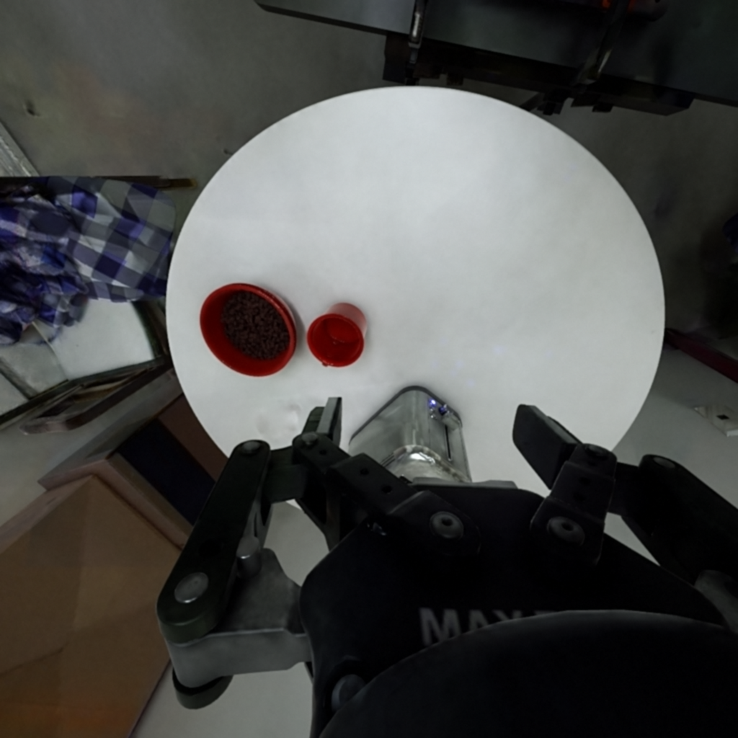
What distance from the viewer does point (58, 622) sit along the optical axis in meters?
0.703

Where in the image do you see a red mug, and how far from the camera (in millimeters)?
[335,331], 577 millimeters

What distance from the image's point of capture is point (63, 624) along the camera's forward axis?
0.711 metres

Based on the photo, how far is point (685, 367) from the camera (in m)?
1.073

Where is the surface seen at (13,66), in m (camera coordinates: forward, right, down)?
(1.078, -1.216, -1.034)

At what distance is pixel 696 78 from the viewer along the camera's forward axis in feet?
1.253

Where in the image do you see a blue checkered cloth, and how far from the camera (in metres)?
(32, 279), 0.792 metres

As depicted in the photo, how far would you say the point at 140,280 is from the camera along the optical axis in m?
0.767

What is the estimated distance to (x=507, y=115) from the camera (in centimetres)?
40.4

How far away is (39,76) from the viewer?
1082mm

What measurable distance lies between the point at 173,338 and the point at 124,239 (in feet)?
1.009

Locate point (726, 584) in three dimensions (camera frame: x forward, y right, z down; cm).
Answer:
(7.2, 8.2, 4.9)

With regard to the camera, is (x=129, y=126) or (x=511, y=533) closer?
(x=511, y=533)

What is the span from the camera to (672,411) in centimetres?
94.9

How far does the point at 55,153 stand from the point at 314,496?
5.947 feet

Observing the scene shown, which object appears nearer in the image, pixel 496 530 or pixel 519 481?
pixel 496 530

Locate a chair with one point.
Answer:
(88, 341)

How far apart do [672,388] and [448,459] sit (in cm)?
102.5

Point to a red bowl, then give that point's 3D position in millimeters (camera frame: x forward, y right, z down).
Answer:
(217, 341), at (562, -270, -48)

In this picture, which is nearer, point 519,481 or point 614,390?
point 614,390

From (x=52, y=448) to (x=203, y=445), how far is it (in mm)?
484
